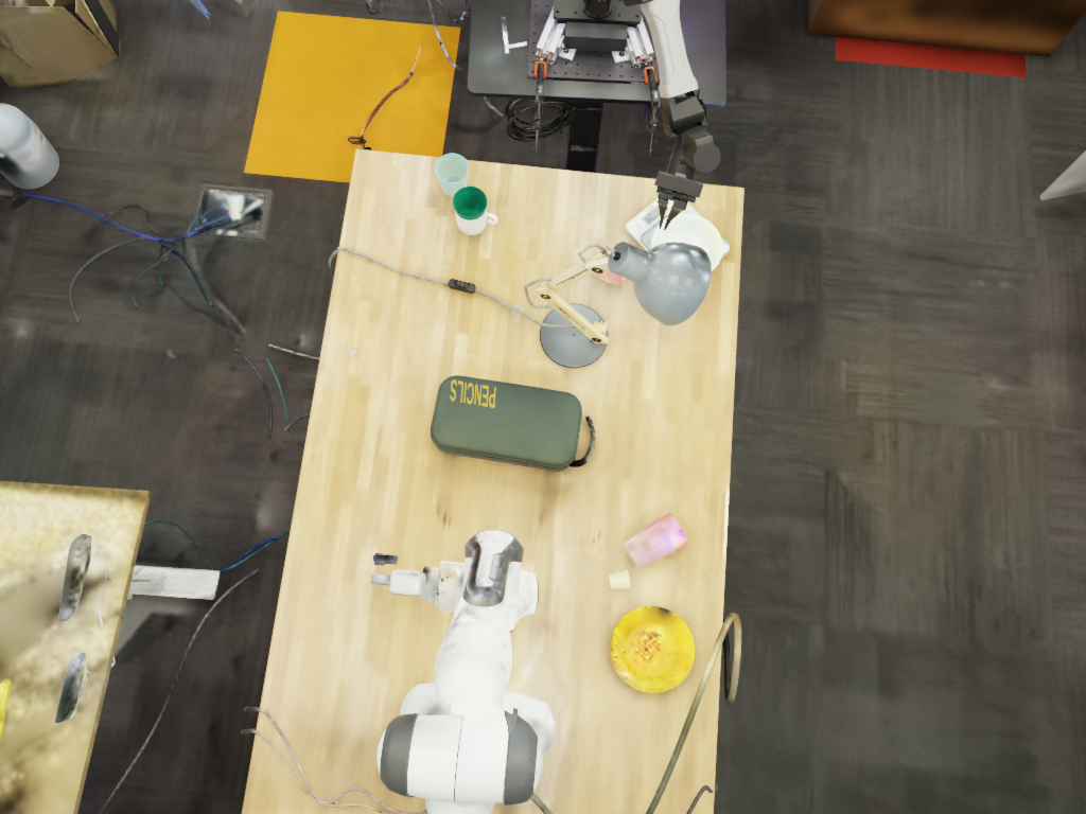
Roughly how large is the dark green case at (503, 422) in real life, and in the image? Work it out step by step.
Real size: about 34.7 cm
Edge pixels: (434, 411), (595, 437)
Size in pixels = sqrt((595 - 434)^2 + (437 - 411)^2) = 163 px
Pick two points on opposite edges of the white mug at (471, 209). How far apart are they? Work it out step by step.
Real size: about 11.0 cm
Edge pixels: (461, 188), (482, 230)
Size in pixels = sqrt((482 - 461)^2 + (230 - 188)^2) = 47 px
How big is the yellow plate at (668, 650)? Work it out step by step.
Real size: about 16.9 cm
Edge pixels: (652, 606), (652, 692)
Size in pixels = 692 - 606 = 86 px
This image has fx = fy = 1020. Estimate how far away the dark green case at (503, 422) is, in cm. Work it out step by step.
Depth = focal length * real size / size in pixels = 1020 * 34.7 / 163 = 217.1 cm
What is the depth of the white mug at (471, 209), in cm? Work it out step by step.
Depth = focal length * real size / size in pixels = 1020 * 11.0 / 47 = 238.7 cm
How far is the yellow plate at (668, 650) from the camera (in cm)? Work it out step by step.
Depth = focal length * real size / size in pixels = 1020 * 16.9 / 86 = 200.4 cm
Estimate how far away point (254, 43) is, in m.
3.278
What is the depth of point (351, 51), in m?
3.277
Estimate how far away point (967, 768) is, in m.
2.699
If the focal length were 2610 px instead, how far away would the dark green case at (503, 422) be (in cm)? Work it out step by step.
Depth = focal length * real size / size in pixels = 2610 * 34.7 / 163 = 555.6 cm
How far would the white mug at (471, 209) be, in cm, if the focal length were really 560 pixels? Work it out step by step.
Depth = focal length * real size / size in pixels = 560 * 11.0 / 47 = 131.1 cm
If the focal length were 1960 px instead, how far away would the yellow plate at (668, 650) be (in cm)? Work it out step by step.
Depth = focal length * real size / size in pixels = 1960 * 16.9 / 86 = 385.2 cm
